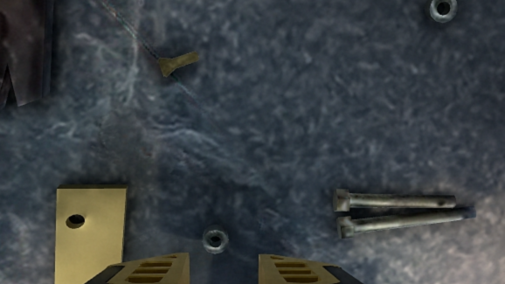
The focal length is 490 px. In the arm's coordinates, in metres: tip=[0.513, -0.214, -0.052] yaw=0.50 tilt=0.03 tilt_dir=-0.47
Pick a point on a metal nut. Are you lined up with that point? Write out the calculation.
Metal nut: pixel (209, 243)
Going straight down, the gripper lands at: (223, 249)
Offset right in the image ≈ -0.006 m
Offset up in the image ≈ 0.006 m
Image right, in the arm's axes = (cos(yaw), sin(yaw)) = (cos(0.50), sin(0.50)) = (0.878, 0.479)
Image up, in the arm's axes = (-sin(yaw), cos(yaw)) = (-0.479, 0.878)
Move = offset right × image right + offset up × image up = -0.006 × (0.878, 0.479) + 0.006 × (-0.479, 0.878) = (-0.008, 0.002) m
Goal = tip + move = (0.513, -0.214) + (-0.008, 0.002) = (0.505, -0.212) m
Length of the move = √((-0.008)² + 0.002²) = 0.008 m
Lined up (within 0.02 m)? 0.008 < 0.02, so yes
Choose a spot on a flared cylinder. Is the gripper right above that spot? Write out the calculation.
Flared cylinder: pixel (192, 56)
Going straight down, the gripper lands at: (223, 249)
Offset right in the image ≈ -0.012 m
Offset up in the image ≈ 0.083 m
Image right, in the arm's axes = (cos(yaw), sin(yaw)) = (cos(0.50), sin(0.50)) = (0.878, 0.479)
Image up, in the arm's axes = (-sin(yaw), cos(yaw)) = (-0.479, 0.878)
Move = offset right × image right + offset up × image up = -0.012 × (0.878, 0.479) + 0.083 × (-0.479, 0.878) = (-0.050, 0.067) m
Goal = tip + move = (0.513, -0.214) + (-0.050, 0.067) = (0.463, -0.147) m
Length of the move = √((-0.050)² + 0.067²) = 0.084 m
Lined up (within 0.02 m)? 0.084 ≥ 0.02, so no
